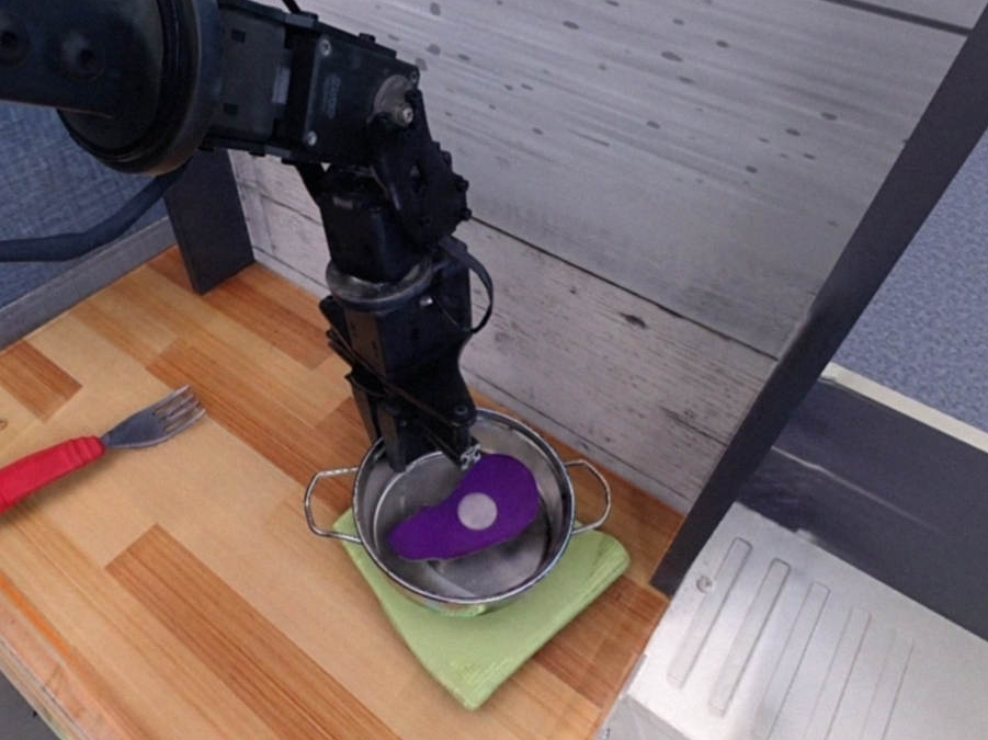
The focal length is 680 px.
Looking at the picture, what's the actual width of the purple toy eggplant (cm)?
Answer: 2.9 cm.
real length of the purple toy eggplant?
[A] 6.4 cm
[B] 4.4 cm
Answer: [A]
